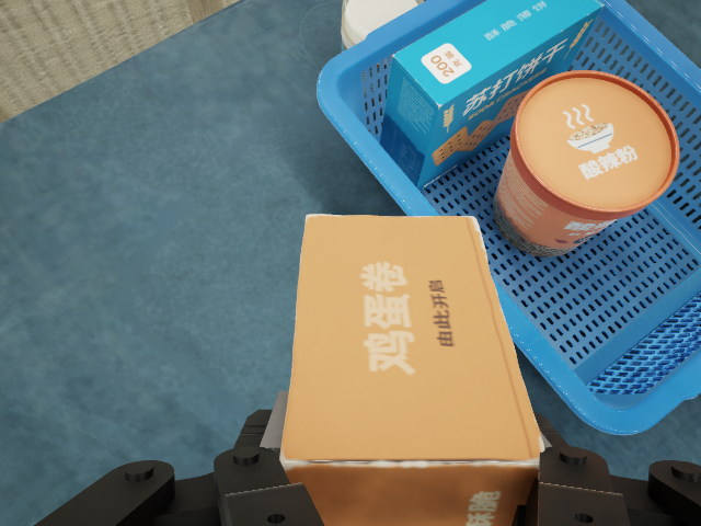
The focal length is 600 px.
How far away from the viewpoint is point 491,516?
12.5cm

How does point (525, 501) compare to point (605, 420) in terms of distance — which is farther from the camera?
point (605, 420)

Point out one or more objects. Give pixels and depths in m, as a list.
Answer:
- blue basket [411, 24]: 0.490 m

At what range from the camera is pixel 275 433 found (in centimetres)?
12.7

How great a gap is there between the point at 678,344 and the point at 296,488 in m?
0.440

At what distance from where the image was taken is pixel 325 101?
461 mm

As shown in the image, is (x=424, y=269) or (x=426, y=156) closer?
(x=424, y=269)

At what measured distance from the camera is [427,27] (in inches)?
19.63

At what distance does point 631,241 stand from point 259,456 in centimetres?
50.7

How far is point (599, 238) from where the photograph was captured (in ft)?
1.767

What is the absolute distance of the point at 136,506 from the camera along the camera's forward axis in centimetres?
9.6

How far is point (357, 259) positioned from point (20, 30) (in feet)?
3.950

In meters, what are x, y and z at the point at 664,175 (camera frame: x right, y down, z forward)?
(0.223, -0.062, 0.427)

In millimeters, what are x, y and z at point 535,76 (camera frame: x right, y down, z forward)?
(150, -152, 490)

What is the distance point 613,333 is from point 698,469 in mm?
433

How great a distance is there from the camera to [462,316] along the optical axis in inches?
5.76

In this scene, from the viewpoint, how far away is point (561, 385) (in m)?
0.388
